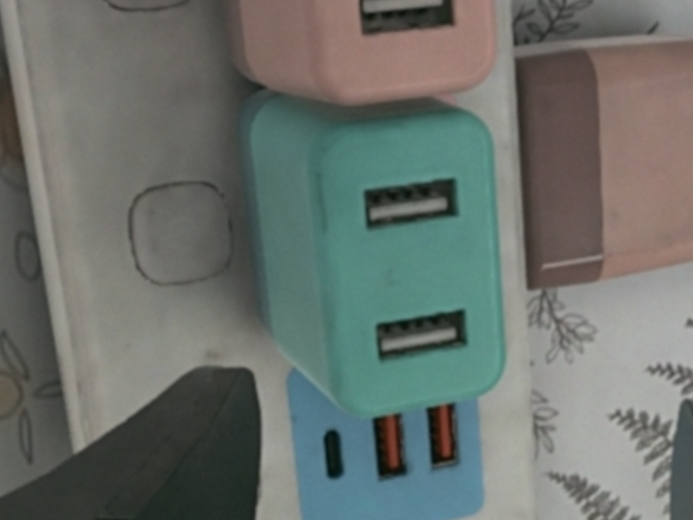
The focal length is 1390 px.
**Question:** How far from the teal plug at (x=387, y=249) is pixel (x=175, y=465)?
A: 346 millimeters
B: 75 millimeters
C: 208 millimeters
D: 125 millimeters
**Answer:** B

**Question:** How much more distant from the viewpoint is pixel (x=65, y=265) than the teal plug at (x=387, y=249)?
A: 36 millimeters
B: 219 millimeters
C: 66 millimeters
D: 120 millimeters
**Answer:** A

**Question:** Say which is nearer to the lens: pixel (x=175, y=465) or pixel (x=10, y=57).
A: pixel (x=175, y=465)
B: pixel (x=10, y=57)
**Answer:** A

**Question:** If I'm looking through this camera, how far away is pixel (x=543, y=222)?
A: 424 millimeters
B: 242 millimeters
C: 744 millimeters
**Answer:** B

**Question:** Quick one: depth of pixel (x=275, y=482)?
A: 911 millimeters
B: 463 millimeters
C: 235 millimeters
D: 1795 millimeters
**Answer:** C

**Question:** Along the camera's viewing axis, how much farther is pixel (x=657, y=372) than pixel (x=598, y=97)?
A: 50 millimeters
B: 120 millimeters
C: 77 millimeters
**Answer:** A

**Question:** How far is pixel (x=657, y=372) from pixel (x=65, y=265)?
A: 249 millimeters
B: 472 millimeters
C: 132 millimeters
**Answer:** C

